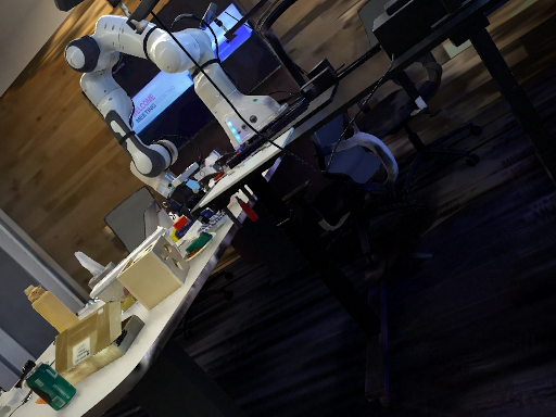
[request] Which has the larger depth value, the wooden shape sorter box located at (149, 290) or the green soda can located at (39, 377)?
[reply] I'd go with the wooden shape sorter box.
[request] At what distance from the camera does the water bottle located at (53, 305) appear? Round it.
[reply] 1.9 meters, roughly.
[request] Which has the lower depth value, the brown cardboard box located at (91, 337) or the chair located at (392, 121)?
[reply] The brown cardboard box is closer to the camera.
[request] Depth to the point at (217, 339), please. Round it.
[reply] 2.8 meters.
